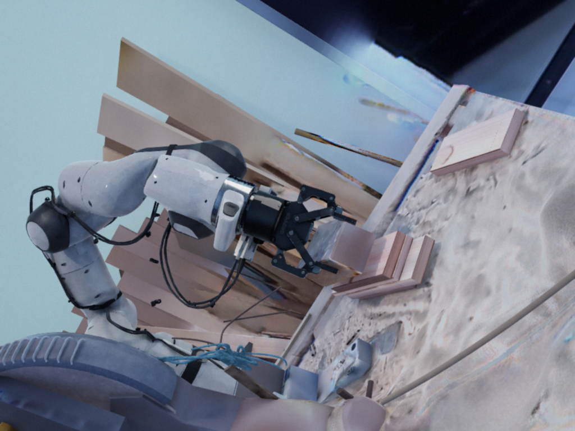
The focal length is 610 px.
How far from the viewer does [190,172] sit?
3.177 feet

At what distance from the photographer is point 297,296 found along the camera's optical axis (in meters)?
2.370

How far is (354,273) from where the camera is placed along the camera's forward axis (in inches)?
38.05

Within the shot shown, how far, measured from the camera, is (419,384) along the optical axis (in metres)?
0.668

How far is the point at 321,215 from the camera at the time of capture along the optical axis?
97.4 cm

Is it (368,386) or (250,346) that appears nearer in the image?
(368,386)

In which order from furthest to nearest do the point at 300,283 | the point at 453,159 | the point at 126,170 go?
1. the point at 300,283
2. the point at 126,170
3. the point at 453,159

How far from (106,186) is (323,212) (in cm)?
44.4

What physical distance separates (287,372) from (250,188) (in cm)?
32.7

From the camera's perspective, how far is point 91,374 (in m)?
0.711

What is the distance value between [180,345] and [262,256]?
970mm

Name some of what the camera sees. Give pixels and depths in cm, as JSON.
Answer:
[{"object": "short wooden block", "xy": [479, 140], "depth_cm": 96.7}]

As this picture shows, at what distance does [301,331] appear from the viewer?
52.52 inches

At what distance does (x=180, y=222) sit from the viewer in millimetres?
1022

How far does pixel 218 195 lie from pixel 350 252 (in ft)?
0.746

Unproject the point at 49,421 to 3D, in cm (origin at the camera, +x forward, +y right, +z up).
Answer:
(68.5, -26.9, -23.2)

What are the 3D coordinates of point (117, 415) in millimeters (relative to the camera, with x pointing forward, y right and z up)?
(689, -192, -227)

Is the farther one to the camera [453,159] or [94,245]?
[94,245]
